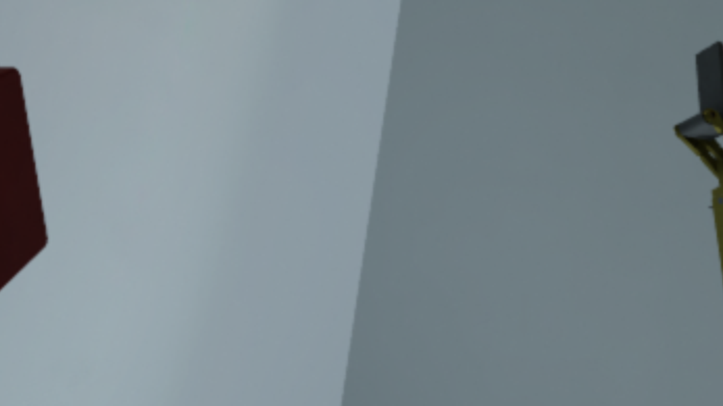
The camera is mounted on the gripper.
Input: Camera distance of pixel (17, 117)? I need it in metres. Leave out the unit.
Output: 0.093
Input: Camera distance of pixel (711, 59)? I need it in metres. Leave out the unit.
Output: 0.599
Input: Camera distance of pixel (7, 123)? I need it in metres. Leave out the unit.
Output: 0.090
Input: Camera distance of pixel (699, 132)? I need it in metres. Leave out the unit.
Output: 0.580
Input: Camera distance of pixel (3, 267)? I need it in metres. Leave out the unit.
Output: 0.090
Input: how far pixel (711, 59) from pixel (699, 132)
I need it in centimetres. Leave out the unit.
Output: 6.1
